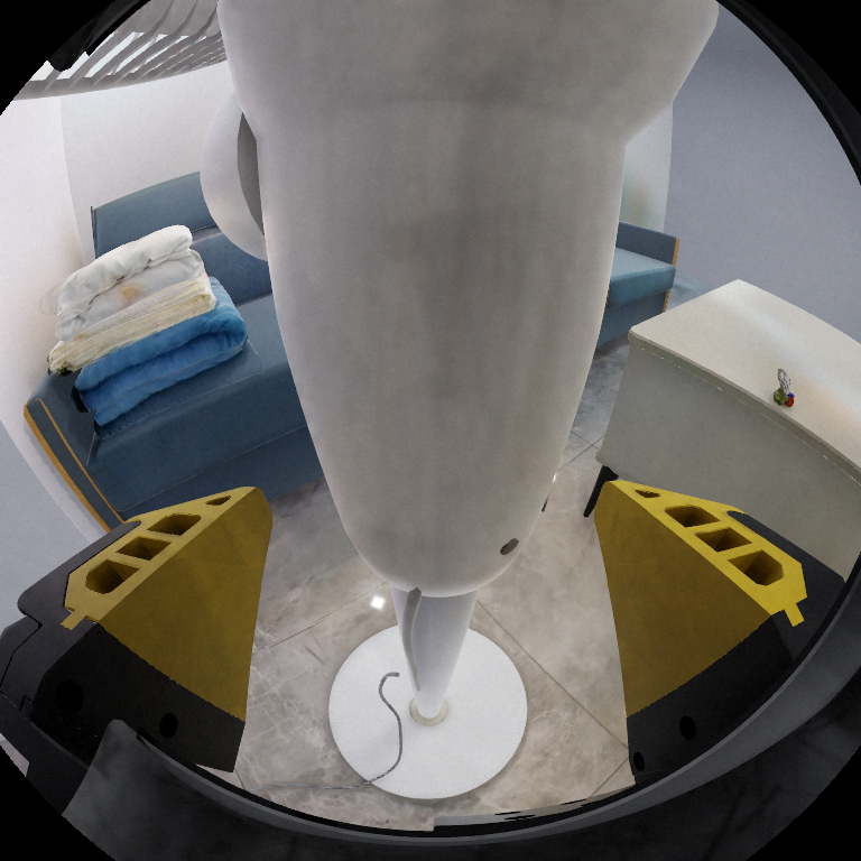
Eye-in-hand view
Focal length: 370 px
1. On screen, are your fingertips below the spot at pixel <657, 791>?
No.
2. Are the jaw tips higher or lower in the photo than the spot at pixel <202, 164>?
Lower.
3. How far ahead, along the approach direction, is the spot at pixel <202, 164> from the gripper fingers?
Approx. 1.0 centimetres.
